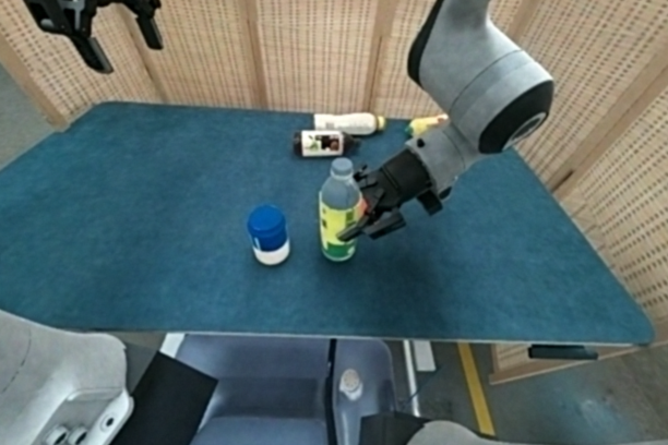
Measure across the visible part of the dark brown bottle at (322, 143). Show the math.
Actual size ≈ 17.4 cm
Edges: (292, 143), (354, 143)
Size in pixels = 354 − 292 = 62 px
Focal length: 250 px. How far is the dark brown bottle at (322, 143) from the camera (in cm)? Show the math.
Distance from the camera = focal length × actual size / size in pixels = 250 × 17.4 / 62 = 70.2 cm
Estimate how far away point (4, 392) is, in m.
0.216
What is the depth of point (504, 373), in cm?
89.8
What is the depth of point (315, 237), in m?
0.529
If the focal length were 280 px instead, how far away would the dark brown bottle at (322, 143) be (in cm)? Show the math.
Distance from the camera = focal length × actual size / size in pixels = 280 × 17.4 / 62 = 78.6 cm
